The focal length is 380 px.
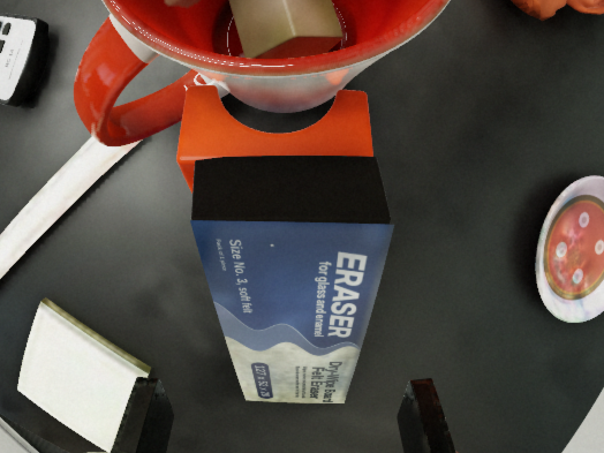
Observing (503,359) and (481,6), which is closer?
(481,6)

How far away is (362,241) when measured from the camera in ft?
0.309

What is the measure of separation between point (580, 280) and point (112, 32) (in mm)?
261

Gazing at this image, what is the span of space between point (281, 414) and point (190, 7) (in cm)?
21.1

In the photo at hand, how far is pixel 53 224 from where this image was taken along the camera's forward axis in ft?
0.603

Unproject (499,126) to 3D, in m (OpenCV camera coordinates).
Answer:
(0.106, -0.055, 0.182)

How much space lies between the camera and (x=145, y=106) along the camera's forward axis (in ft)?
0.460

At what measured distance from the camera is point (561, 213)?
18.5 centimetres

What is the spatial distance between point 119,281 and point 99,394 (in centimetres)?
7.3

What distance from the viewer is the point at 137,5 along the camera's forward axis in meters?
0.076

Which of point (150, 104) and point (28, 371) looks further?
point (28, 371)

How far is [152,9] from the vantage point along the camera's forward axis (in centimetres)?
8.7

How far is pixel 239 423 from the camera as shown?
0.205m

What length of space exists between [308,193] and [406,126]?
0.352 feet

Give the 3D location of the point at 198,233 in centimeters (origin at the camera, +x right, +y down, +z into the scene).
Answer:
(-2.6, 0.2, 9.4)

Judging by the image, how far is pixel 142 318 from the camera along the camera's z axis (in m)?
0.193
